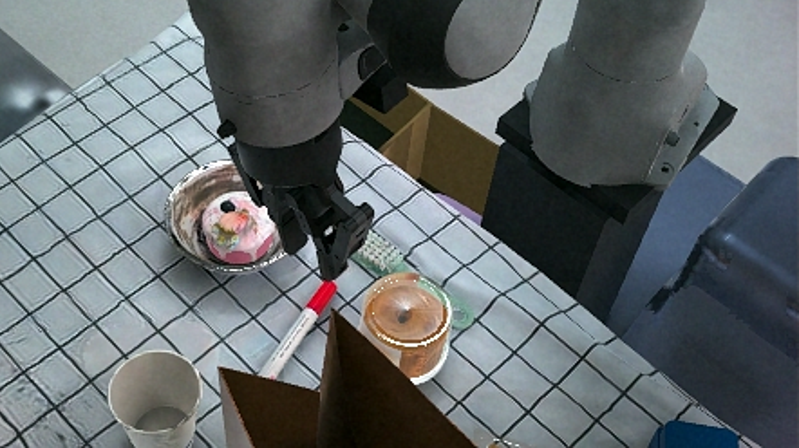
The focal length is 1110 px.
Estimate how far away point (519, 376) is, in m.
1.02
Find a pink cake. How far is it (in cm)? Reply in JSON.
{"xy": [248, 239], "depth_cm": 104.9}
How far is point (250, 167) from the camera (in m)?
0.77
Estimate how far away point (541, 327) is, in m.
1.04
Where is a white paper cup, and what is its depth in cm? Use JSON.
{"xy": [152, 391], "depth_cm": 95.7}
